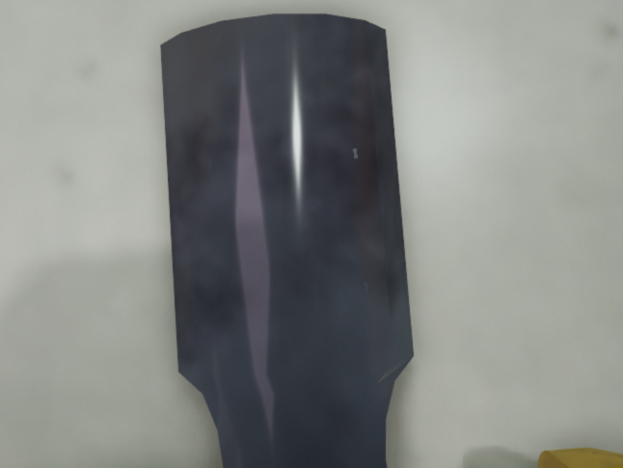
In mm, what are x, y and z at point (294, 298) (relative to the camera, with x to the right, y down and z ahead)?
(-2, 8, 99)

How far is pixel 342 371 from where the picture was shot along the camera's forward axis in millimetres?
100

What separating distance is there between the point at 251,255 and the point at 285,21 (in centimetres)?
3.1

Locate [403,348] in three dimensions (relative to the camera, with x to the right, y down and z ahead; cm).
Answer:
(1.3, 1.6, 10.7)

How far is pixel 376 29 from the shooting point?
0.109 meters

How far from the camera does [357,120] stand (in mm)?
104

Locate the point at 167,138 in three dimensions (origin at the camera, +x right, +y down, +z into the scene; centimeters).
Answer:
(-2.1, -1.4, 10.9)

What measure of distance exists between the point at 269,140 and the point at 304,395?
0.033m

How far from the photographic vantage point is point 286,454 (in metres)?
0.098

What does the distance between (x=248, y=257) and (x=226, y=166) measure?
0.012 metres

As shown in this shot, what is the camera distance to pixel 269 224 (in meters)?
0.100

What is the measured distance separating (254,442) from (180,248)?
0.091 feet

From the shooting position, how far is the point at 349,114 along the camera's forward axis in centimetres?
10.4

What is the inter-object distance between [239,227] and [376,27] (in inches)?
1.39

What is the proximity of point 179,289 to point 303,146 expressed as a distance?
0.027 meters

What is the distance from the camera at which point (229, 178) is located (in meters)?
0.101

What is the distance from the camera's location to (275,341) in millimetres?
99

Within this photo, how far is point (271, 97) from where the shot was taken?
100 mm
